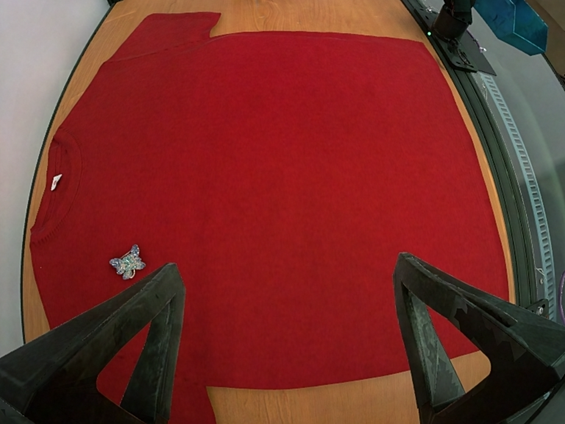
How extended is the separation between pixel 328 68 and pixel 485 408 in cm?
38.8

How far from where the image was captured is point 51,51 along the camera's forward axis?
302mm

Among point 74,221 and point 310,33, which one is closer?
point 74,221

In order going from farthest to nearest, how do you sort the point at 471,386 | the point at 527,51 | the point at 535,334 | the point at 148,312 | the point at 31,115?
the point at 527,51 → the point at 31,115 → the point at 471,386 → the point at 148,312 → the point at 535,334

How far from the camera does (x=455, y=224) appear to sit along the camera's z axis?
10.45 inches

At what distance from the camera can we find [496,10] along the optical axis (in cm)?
35.7

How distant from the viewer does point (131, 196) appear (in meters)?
0.273

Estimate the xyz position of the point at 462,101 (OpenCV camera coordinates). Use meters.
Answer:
(0.293, -0.179, 0.327)

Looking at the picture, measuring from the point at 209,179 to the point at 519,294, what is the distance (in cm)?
44.2

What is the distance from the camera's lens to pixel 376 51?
344 millimetres

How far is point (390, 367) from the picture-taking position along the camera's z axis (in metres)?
0.223

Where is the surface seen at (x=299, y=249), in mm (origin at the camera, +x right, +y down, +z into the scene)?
(17, 38, 258)

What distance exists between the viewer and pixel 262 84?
31.8 cm

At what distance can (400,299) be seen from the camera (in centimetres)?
8.9

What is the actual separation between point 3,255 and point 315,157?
492 mm

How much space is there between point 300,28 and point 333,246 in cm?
36.0

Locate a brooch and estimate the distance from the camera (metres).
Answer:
(126, 263), 0.244 metres

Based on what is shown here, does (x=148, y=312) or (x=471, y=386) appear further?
(x=471, y=386)
